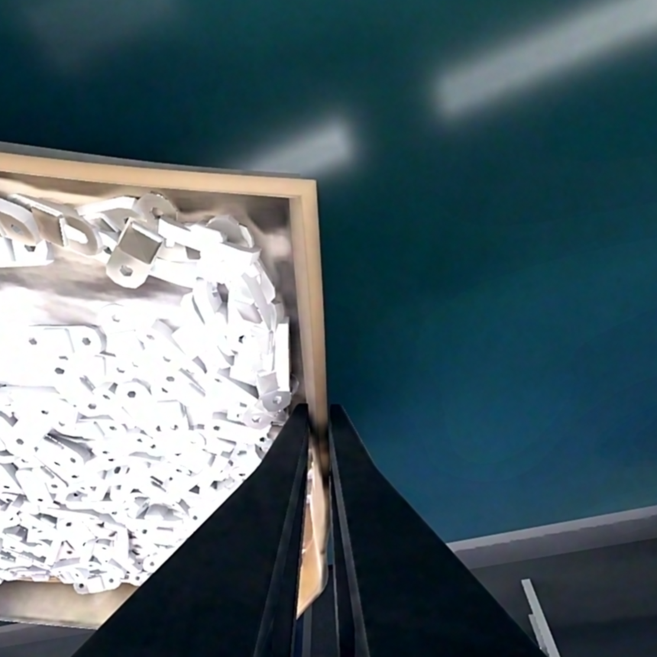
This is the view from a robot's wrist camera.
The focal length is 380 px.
### please estimate depth for the shallow open-top box near (306, 241)
Answer in centimetres.
6.7 cm

### The point at (260, 235) closer than the point at (389, 168)?
Yes

### depth from camera for the point at (596, 191)
Answer in centimetres.
14.1 cm

### What's the distance from my viewpoint to the point at (41, 233) (centimetres)?
7.9 cm

### How much is the distance from the shallow open-top box near (306, 241) to the point at (260, 235) (centimetres)?
1.9 cm

### What distance is the point at (344, 535) from the camera at (centimetres)?
6.2 cm

